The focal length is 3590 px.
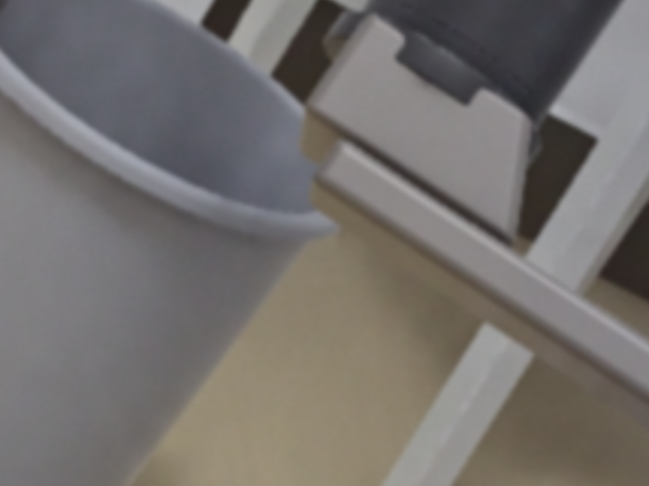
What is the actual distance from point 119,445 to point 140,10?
0.786 ft

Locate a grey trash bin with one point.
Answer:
(13, 384)

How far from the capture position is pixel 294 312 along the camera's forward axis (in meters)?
2.328

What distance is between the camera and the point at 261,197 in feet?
6.048

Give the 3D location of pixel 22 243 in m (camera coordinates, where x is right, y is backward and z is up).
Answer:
(-0.142, -1.686, 0.000)

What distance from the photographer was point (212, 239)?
1.690m

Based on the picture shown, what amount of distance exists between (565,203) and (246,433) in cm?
24.6

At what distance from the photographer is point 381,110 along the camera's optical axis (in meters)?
1.307

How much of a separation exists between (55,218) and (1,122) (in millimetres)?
52

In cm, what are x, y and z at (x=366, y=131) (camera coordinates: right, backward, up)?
(1.5, -130.5, 4.1)

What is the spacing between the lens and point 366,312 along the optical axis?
2.399 meters

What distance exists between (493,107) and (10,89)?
41.2 cm

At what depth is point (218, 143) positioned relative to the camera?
1.863 m

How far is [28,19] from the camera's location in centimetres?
183.4

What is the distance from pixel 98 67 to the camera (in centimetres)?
186.4
